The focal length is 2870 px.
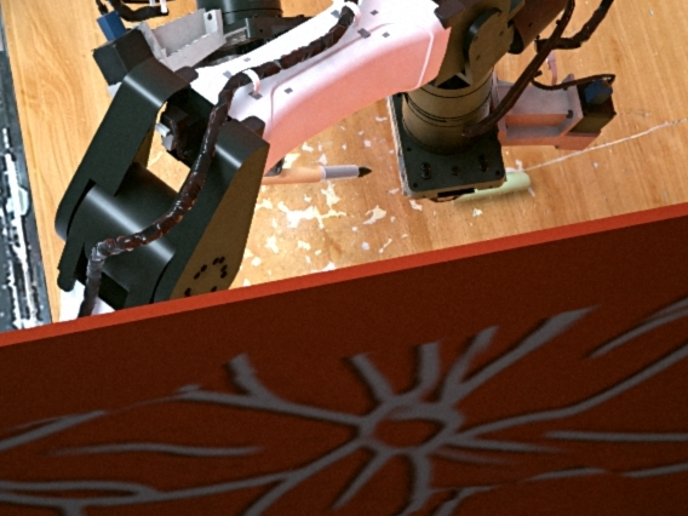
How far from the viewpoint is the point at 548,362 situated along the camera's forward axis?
1.010 meters

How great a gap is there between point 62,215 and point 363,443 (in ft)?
2.096

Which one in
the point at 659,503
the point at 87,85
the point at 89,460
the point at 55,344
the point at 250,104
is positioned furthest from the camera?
the point at 87,85

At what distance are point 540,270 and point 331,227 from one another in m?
1.107

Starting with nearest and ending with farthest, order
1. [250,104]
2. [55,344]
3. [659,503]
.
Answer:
[55,344] → [659,503] → [250,104]

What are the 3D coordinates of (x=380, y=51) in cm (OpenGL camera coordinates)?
(2.2, 12.1, -168.3)

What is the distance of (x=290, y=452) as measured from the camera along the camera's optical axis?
3.366 ft

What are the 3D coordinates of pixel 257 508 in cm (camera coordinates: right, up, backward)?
(-3.2, -9.2, -105.6)

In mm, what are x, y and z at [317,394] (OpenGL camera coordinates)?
(-9, -47, -995)

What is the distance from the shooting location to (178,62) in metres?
1.887

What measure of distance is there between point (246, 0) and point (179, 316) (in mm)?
1000

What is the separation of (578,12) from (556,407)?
3.771 feet

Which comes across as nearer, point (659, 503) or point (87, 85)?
point (659, 503)

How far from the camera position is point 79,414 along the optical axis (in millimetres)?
973

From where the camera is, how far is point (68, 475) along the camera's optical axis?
3.303 ft

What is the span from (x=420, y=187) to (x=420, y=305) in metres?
0.929

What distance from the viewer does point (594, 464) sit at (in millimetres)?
1083

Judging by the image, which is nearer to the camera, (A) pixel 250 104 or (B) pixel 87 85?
(A) pixel 250 104

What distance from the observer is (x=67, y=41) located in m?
2.158

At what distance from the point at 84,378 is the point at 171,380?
3.1cm

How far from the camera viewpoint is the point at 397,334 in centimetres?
97.3

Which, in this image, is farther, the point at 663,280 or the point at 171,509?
the point at 171,509

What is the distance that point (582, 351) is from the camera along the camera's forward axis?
1.009 m
